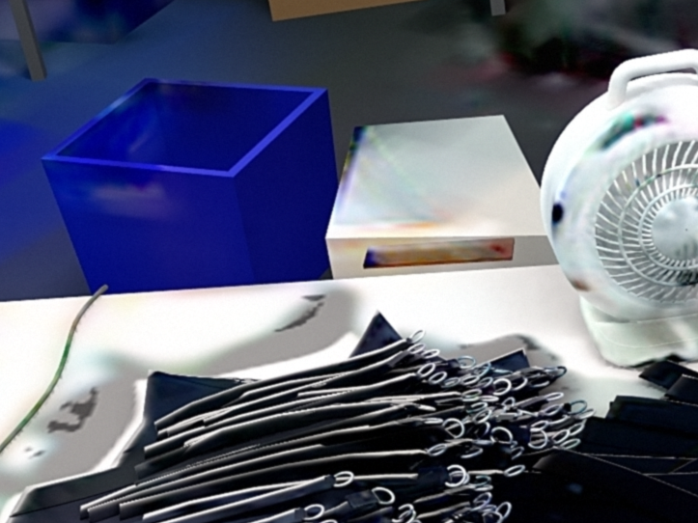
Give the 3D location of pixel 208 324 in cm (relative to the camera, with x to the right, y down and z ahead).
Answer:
(-16.5, 7.4, 170.9)

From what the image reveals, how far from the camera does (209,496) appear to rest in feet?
4.385

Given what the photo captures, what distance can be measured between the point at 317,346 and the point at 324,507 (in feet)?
1.203

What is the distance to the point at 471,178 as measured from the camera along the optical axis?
2003 mm

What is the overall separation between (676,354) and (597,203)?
0.178m

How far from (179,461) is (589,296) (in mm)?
454

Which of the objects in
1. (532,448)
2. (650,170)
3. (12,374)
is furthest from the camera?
(12,374)

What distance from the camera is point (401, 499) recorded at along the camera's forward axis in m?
1.298

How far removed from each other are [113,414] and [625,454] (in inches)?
21.85

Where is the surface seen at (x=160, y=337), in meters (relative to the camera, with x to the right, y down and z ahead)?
(-0.219, 0.088, 1.702)

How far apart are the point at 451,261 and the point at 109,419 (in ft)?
1.464

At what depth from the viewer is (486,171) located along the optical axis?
2016mm

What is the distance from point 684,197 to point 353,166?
725mm

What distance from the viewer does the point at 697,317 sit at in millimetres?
1517

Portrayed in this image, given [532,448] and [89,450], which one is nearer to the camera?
[532,448]

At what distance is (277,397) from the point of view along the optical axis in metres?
1.469

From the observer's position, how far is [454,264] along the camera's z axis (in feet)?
6.228

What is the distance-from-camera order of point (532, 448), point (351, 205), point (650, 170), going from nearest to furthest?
point (532, 448), point (650, 170), point (351, 205)

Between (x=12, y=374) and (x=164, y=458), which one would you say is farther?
(x=12, y=374)

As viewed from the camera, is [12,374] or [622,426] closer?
[622,426]

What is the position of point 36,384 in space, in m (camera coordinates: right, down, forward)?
(-0.355, 0.140, 1.657)

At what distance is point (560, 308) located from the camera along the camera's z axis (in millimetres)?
1621

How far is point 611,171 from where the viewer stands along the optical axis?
1.441 m
